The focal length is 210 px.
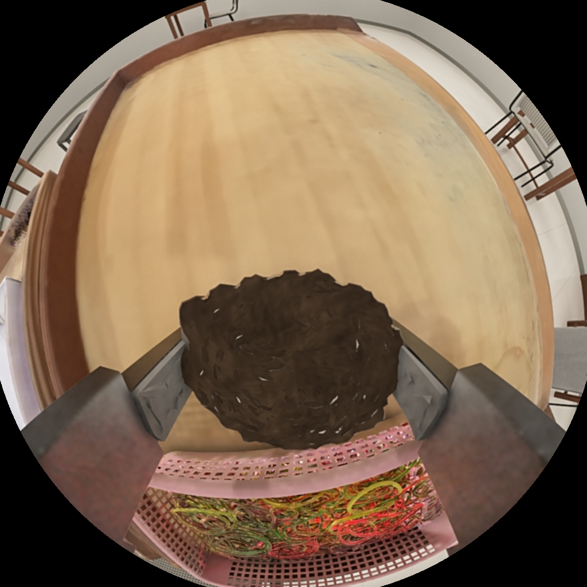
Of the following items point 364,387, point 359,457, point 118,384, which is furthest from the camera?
point 359,457

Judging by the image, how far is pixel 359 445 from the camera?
0.285ft

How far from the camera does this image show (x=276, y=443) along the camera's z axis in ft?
0.147

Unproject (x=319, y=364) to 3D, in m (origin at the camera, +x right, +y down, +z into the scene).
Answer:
(0.006, 0.016, 0.047)

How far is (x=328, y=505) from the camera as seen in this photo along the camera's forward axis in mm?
91

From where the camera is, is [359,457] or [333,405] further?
[359,457]

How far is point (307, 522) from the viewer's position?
7.9 cm

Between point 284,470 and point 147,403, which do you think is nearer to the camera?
point 147,403

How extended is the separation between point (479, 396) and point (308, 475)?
70 millimetres

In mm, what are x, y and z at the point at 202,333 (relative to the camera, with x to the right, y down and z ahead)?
(-23, 10, 48)

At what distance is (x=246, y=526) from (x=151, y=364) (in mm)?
171

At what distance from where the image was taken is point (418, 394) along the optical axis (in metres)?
0.036

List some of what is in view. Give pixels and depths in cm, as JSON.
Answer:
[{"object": "pink plastic basket", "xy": [376, 463], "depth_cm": 5.7}]

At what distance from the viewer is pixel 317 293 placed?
1.95 inches

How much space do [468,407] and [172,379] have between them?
0.200ft

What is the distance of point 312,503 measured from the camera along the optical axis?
9.1cm

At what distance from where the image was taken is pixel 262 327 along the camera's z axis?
48mm
